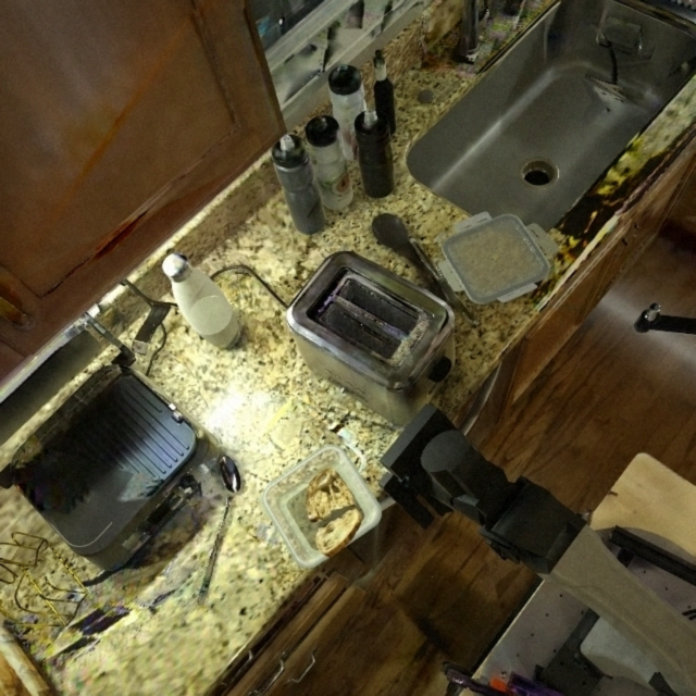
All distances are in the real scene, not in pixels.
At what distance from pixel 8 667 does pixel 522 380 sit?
56.20 inches

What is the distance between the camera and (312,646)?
1.559 meters

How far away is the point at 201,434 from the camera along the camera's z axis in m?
1.140

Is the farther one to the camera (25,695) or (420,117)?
(420,117)

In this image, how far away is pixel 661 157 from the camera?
1350mm

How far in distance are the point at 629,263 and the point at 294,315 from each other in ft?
4.770

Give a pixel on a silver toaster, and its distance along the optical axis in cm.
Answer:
[361, 352], 103.2 cm

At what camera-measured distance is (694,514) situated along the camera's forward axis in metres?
1.091

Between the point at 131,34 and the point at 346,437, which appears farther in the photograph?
the point at 346,437

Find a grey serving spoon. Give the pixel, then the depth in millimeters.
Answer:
(389, 234), 1347 millimeters

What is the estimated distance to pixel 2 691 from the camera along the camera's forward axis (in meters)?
0.966

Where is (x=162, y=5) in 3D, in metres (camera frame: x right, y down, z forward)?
(-0.181, -0.334, 0.617)

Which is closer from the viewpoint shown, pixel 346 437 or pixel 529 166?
pixel 346 437

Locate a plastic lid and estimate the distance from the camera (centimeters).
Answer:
(499,240), 131.0 centimeters

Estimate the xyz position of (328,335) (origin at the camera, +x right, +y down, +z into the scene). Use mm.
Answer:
(-32, -21, 1051)

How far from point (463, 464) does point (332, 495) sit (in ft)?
1.675

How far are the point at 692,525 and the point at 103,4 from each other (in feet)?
3.739

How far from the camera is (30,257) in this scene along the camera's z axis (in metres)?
0.678

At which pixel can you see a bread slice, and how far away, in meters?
(345,526), 1.063 meters

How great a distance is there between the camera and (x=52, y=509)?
3.600ft

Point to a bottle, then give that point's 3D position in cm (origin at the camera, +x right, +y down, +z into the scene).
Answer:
[196,306], at (-26.8, -7.4, 111.7)

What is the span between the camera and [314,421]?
1201mm
